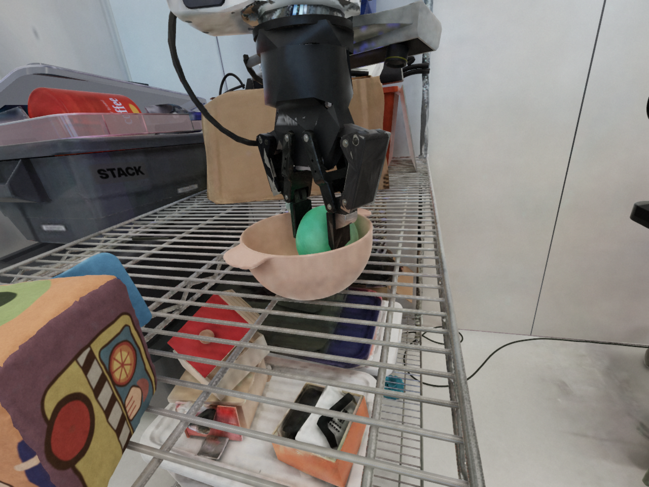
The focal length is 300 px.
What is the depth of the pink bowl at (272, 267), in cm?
23.8
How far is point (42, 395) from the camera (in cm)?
11.3
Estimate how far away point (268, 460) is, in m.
0.549
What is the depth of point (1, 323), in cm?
12.1
